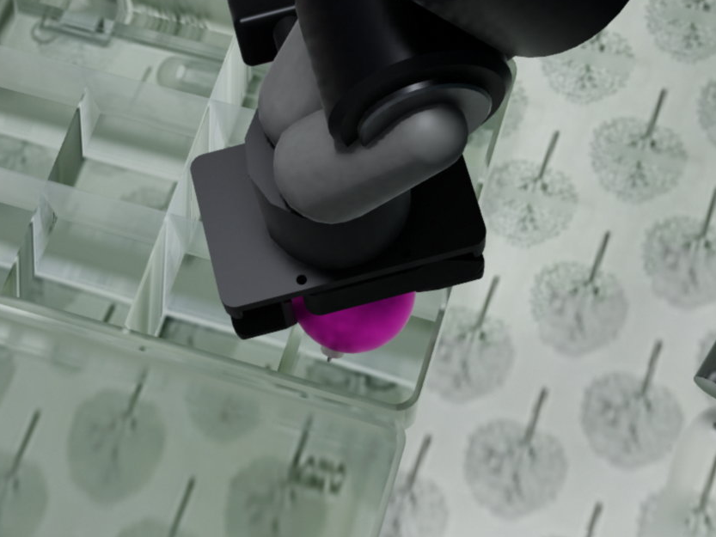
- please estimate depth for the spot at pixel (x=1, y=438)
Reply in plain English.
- The spot at pixel (x=1, y=438) is at a depth of 25.9 inches.
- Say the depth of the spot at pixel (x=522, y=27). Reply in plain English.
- The distance from the camera to the spot at pixel (x=522, y=27) comes out to 14.6 inches.
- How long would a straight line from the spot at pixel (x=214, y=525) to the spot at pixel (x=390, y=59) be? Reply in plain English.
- The segment joining the spot at pixel (x=214, y=525) and the spot at pixel (x=390, y=59) has a length of 12.5 inches.
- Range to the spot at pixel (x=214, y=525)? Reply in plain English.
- The estimated depth of the spot at pixel (x=214, y=525) from the camera is 25.2 inches.
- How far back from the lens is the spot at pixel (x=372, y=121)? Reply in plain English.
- The spot at pixel (x=372, y=121) has a depth from the camera of 15.9 inches.
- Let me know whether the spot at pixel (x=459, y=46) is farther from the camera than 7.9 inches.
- yes
